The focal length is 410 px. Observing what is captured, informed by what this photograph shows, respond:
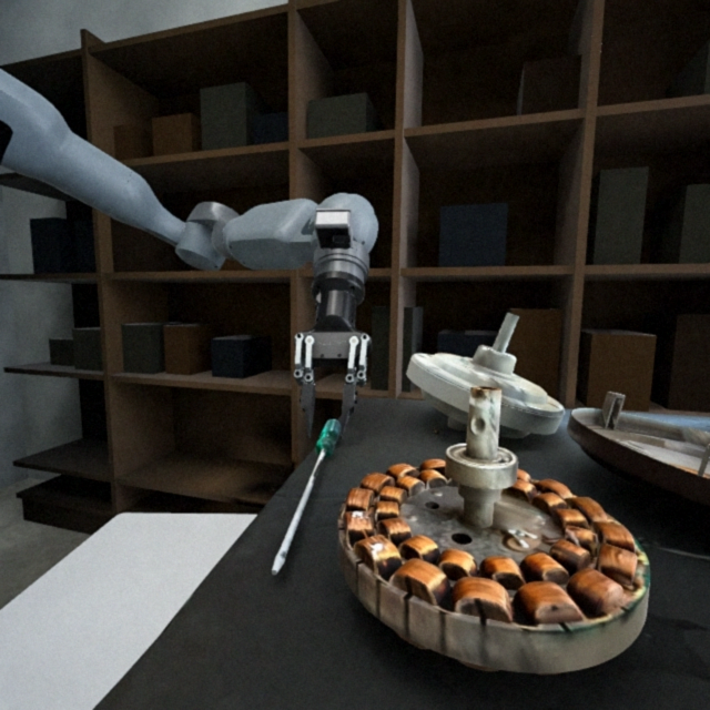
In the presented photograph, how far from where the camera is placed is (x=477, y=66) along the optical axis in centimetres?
125.2

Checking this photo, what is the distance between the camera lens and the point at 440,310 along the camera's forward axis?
1.366 metres

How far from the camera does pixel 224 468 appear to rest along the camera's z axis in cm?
156.2

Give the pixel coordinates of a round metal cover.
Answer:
(656,448)

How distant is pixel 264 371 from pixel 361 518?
4.436 ft

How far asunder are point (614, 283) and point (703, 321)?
278 mm

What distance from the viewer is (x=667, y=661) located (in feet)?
0.585

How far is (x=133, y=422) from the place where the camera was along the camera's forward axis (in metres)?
1.533

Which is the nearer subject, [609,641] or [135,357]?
[609,641]

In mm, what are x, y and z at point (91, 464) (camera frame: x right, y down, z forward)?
(-1022, 424, 1590)

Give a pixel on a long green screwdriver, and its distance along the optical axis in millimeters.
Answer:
(325, 438), 412 millimeters

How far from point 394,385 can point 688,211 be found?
0.822 m

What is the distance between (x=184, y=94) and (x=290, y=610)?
72.58 inches

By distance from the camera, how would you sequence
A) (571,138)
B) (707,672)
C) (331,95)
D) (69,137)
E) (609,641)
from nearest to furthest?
(609,641) → (707,672) → (69,137) → (571,138) → (331,95)

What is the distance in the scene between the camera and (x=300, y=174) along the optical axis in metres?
1.159

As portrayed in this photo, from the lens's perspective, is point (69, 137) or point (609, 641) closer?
point (609, 641)

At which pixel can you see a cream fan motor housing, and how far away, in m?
[535, 409], 0.424 m

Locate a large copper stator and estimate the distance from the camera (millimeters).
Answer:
(446,566), 167 millimeters

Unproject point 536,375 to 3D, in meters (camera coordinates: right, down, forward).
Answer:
(0.471, 0.053, 1.065)

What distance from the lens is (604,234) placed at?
102.1cm

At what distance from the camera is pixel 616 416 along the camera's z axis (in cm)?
40.3
